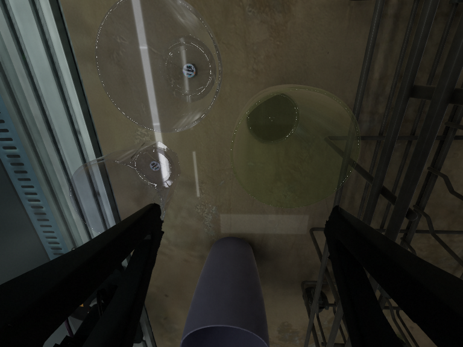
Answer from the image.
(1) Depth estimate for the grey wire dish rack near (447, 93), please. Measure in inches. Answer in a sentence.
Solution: The grey wire dish rack near (447, 93) has a depth from the camera of 3 in.
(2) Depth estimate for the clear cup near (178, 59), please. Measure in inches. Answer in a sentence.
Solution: The clear cup near (178, 59) has a depth from the camera of 8 in.
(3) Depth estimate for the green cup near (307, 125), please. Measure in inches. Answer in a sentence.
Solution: The green cup near (307, 125) has a depth from the camera of 8 in.
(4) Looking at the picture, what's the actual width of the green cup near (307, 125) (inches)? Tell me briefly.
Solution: The width of the green cup near (307, 125) is 3 in.
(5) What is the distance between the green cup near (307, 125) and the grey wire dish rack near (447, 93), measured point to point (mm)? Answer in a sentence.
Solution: Between the green cup near (307, 125) and the grey wire dish rack near (447, 93), the distance is 137 mm.
